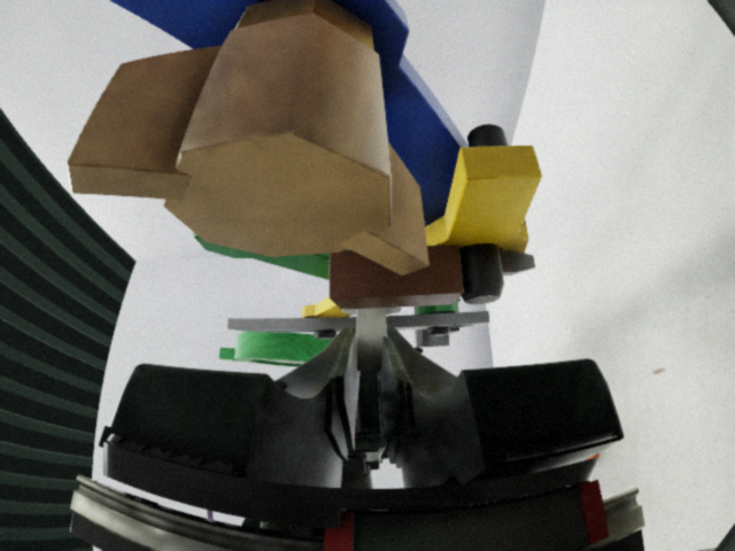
Which of the spot at (401,339) and the spot at (518,36) is the camera farther from?
spot at (518,36)
Which is closer to the camera if you compare the grey slotted bar @ (457,320) and the spot at (340,302)?
spot at (340,302)
Depth of the yellow bar @ (504,172) from the viewer in centimeters? Digits only.
5.0
Measure how far the spot at (481,33) and the yellow bar @ (504,172) are from each other. Measure in centimeters. Digits only.
39.0
